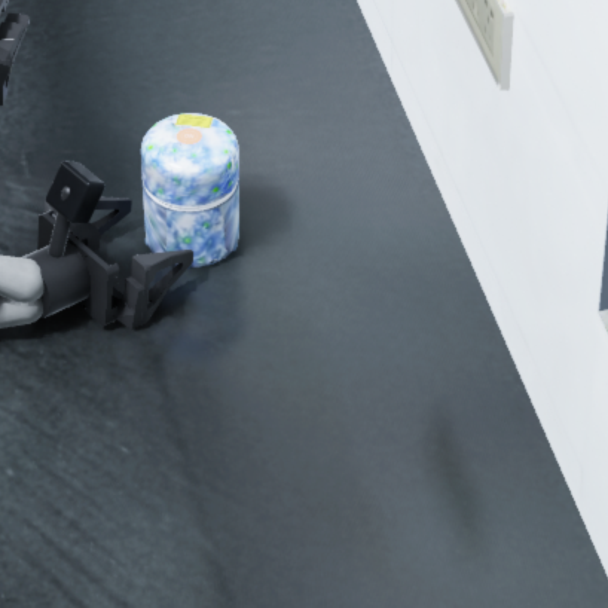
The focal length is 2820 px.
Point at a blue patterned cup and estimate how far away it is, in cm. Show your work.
Location: (182, 232)
Edges: (145, 227), (239, 223)
Size in pixels = √((239 − 145)² + (227 − 223)²) = 94 px
Actual size ≈ 8.5 cm
Depth = focal length × actual size / size in pixels = 2820 × 8.5 / 94 = 255.0 cm
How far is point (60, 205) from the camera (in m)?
2.460
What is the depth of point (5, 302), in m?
2.480
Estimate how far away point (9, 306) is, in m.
2.479
